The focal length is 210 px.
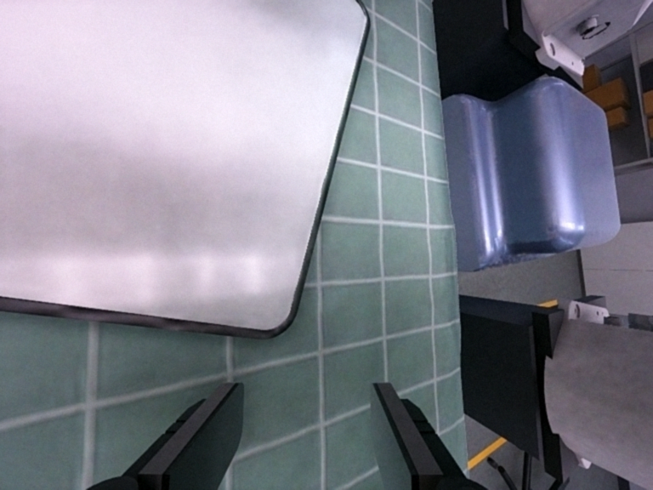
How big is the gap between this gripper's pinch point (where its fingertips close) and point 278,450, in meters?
0.057

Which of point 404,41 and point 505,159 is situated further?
point 505,159

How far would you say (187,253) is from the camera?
9.1 centimetres

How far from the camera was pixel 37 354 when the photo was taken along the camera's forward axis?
0.241 feet

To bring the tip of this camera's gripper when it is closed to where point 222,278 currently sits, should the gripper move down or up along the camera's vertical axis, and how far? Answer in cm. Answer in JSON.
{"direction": "up", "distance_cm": 4.5}

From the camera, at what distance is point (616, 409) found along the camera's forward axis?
0.187 m

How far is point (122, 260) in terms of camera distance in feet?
0.266

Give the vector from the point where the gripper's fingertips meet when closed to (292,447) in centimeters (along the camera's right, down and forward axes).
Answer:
(-1.0, 4.5, 3.5)

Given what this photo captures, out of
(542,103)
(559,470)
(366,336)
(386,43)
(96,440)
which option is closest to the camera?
(96,440)

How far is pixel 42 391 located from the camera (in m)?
0.074

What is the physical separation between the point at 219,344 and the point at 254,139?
0.332 ft

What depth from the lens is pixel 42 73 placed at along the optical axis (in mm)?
75

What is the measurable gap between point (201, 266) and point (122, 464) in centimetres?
7.9

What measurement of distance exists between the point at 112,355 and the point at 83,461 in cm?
3.7

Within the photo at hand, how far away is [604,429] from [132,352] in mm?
370

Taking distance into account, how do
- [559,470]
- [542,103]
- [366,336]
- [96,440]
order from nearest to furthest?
[96,440]
[366,336]
[559,470]
[542,103]

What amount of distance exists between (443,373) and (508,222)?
241mm

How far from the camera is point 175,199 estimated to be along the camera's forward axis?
0.296ft

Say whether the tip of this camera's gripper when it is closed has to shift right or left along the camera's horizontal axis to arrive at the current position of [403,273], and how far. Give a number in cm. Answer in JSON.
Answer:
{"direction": "right", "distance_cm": 6.3}

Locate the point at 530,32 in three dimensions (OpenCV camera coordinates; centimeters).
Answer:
(24.9, -25.9, 25.8)

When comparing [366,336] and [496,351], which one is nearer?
[366,336]

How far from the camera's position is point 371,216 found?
0.467 ft

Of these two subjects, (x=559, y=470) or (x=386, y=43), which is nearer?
(x=386, y=43)

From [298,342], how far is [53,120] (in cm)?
13.4

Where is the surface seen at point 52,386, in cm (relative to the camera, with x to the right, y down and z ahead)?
(-9.7, 5.0, 7.5)

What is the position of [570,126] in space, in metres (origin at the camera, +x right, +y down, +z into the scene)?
(0.288, -0.140, 0.249)

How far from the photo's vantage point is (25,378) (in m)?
0.072
